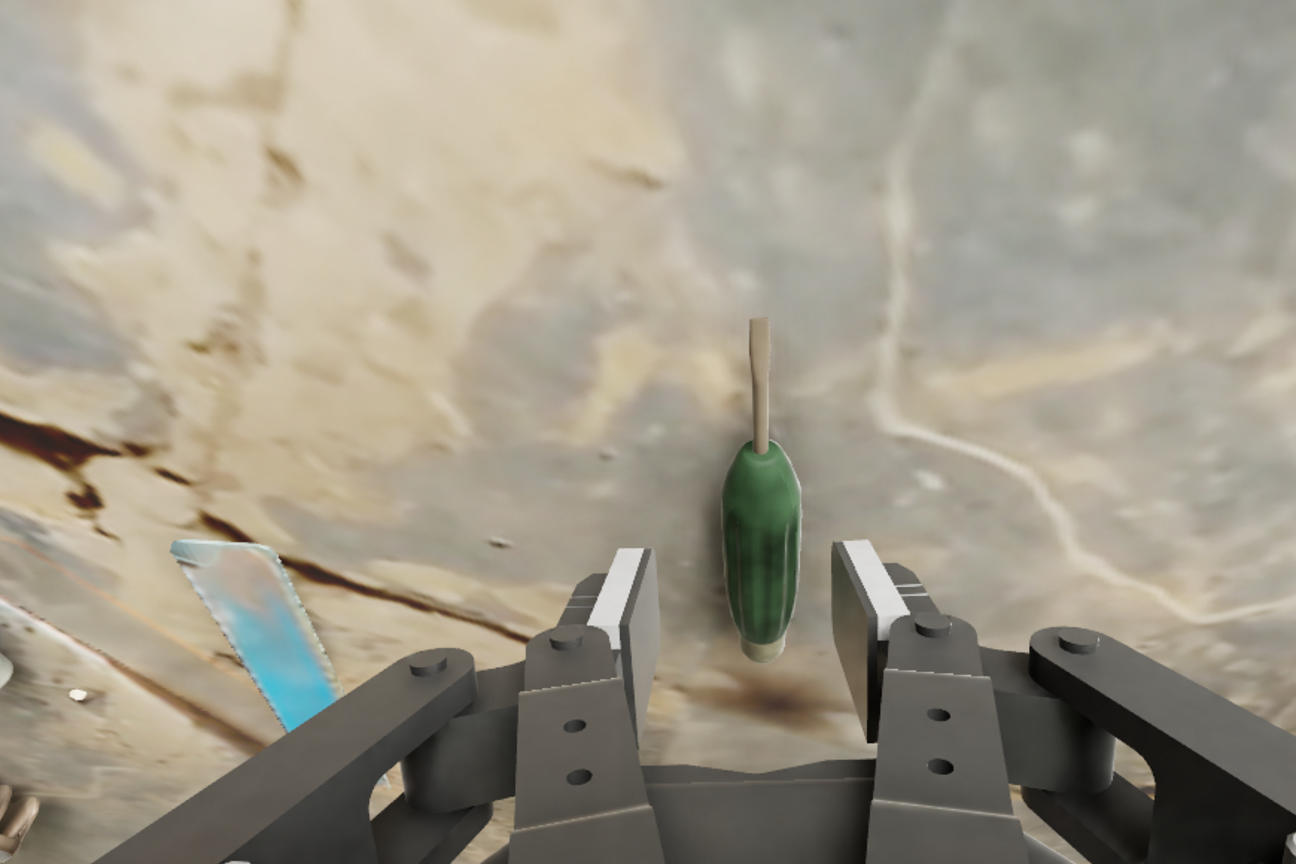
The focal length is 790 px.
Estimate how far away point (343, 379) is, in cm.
14.8
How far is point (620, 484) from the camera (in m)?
0.167
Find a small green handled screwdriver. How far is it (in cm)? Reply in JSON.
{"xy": [760, 559], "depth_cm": 15.9}
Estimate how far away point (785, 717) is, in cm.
23.8
